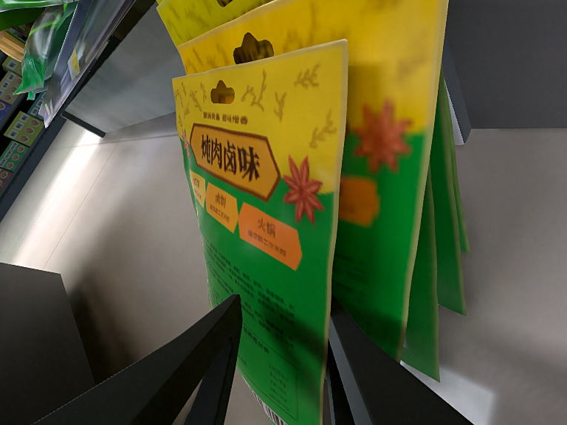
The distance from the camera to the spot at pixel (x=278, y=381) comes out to 11.5 cm.
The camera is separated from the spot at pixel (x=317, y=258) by 7.7 cm.
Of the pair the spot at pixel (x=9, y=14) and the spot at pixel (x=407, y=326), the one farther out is the spot at pixel (x=9, y=14).
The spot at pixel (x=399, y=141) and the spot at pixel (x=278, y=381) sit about 10.8 cm from each other.
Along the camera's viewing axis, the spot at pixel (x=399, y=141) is 6.1 cm out.
